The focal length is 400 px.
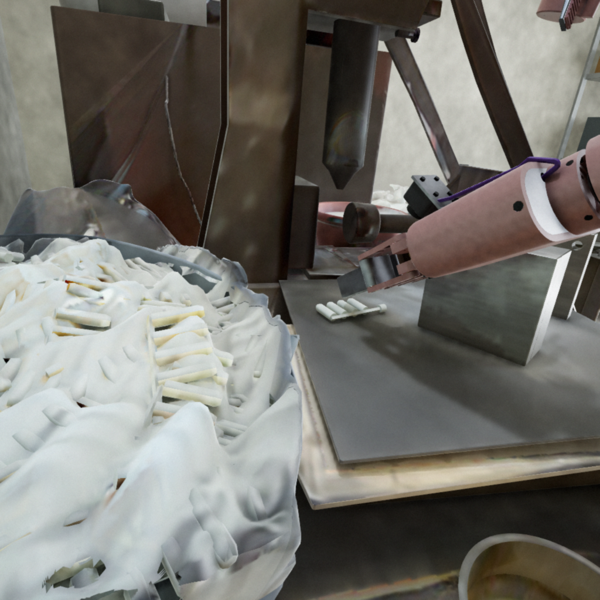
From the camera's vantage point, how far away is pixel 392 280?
0.29 meters

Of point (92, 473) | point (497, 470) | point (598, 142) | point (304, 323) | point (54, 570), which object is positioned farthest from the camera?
point (304, 323)

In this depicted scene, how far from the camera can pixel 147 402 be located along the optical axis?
19.0 cm

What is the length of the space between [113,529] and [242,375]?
10.6 centimetres

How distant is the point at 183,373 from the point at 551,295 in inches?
11.20

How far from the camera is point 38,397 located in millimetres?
172

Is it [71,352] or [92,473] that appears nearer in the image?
[92,473]

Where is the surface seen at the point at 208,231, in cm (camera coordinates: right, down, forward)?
(-10.3, -7.7, 44.5)

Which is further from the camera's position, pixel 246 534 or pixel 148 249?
pixel 148 249

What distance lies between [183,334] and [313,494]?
0.362 ft

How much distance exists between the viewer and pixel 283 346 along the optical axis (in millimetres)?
227

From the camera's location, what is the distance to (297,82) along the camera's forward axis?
40.6 centimetres

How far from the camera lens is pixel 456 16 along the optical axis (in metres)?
0.41

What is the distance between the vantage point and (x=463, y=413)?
0.26m

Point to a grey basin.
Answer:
(283, 380)

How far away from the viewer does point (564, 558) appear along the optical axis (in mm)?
231

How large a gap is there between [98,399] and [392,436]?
0.16 m

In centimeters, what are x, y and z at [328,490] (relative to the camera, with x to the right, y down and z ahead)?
(1.5, 10.4, 21.5)
